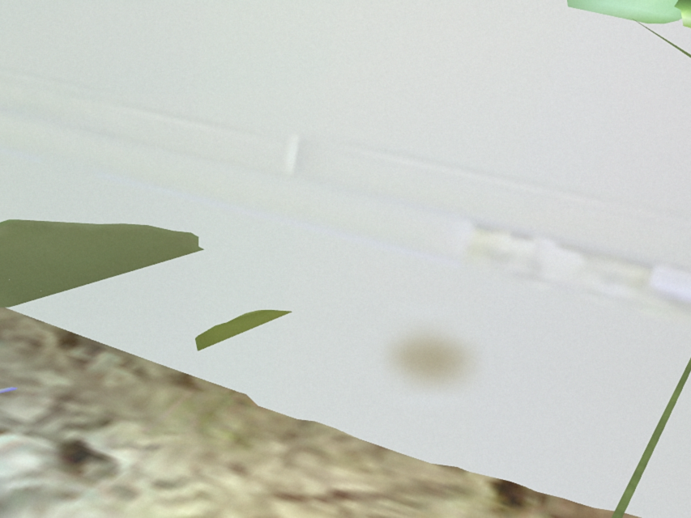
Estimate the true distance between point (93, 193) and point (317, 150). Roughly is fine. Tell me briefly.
The Euclidean distance from point (93, 193) to point (317, 150) measures 0.06 m.

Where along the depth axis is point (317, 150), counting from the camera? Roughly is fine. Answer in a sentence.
As far as I can tell, point (317, 150) is 0.20 m from the camera.

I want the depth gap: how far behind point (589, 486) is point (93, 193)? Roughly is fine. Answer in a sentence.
The distance from the camera to point (93, 193) exceeds that to point (589, 486) by 0.03 m.

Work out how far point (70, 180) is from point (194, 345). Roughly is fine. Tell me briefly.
Between point (70, 180) and point (194, 345), the distance is 0.06 m.

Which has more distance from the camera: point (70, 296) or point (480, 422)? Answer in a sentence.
Between point (480, 422) and point (70, 296), the object deeper in the scene is point (70, 296).

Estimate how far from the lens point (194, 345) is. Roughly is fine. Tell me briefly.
In camera coordinates, point (194, 345) has a depth of 0.21 m.

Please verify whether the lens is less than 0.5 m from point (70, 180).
Yes.

